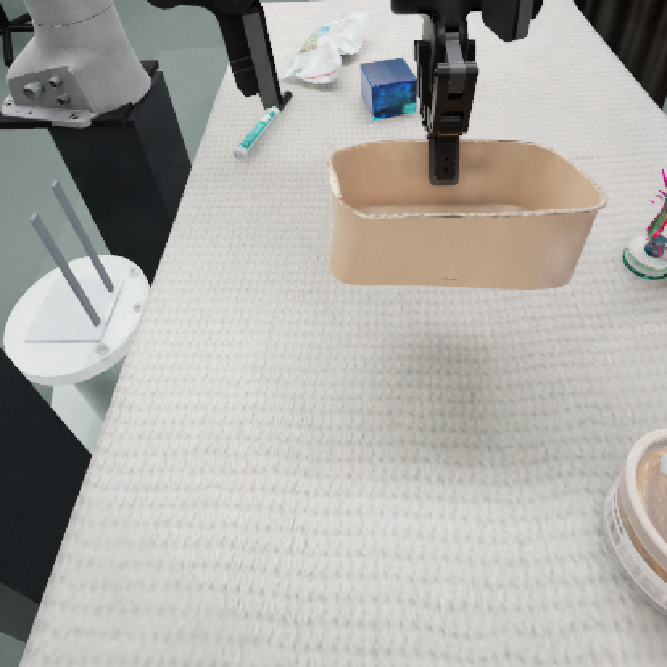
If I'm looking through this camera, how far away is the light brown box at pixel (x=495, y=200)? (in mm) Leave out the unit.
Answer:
401
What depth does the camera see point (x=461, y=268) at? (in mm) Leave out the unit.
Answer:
326
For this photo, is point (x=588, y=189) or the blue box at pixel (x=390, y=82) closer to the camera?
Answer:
point (x=588, y=189)
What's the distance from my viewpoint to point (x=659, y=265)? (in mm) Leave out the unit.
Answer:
497
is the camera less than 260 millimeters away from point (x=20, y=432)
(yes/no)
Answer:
No
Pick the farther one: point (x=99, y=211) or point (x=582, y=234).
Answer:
point (x=99, y=211)
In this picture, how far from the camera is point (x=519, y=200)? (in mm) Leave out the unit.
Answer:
395
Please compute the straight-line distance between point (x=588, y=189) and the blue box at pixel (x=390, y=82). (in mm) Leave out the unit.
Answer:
384
